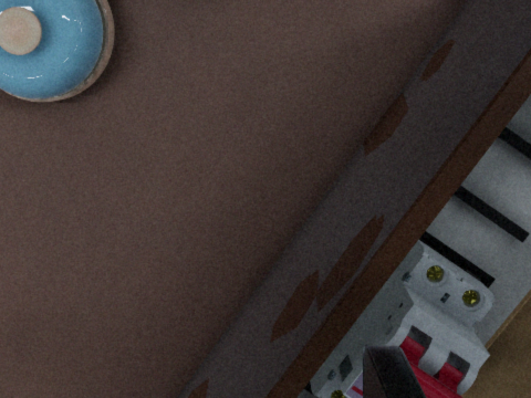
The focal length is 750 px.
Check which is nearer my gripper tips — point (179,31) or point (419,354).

Nearer: point (419,354)

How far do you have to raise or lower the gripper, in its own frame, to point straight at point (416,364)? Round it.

The gripper should go 2 inches down.

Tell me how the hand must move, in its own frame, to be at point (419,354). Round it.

The hand-frame displacement from the fingertips to point (419,354) is 3 inches right, 2 inches down and 4 inches forward.

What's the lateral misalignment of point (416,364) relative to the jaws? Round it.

Close to 3 inches right.

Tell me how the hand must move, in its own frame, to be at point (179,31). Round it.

Move 1 inch left, 3 inches up and 8 inches forward.

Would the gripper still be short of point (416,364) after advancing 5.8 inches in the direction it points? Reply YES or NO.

NO.

